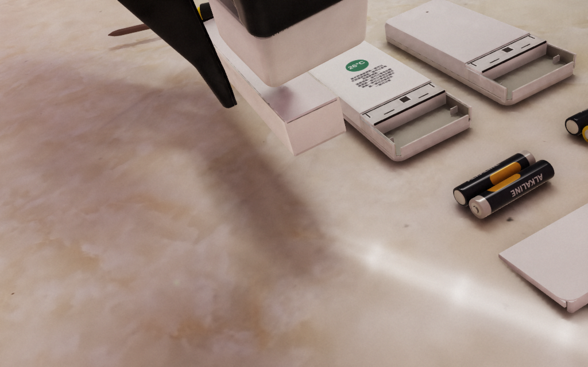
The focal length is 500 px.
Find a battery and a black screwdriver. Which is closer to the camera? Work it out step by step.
Battery: at (528, 182), depth ≈ 23.7 cm
Black screwdriver: at (141, 27), depth ≈ 50.2 cm
Compare the depths: 23.7 < 50.2
Closer: battery
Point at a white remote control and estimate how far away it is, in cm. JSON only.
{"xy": [515, 53], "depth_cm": 31.1}
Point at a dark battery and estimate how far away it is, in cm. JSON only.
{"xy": [581, 117], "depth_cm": 26.0}
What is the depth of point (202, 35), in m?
0.19
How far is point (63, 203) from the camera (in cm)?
32.7
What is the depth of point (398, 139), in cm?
28.9
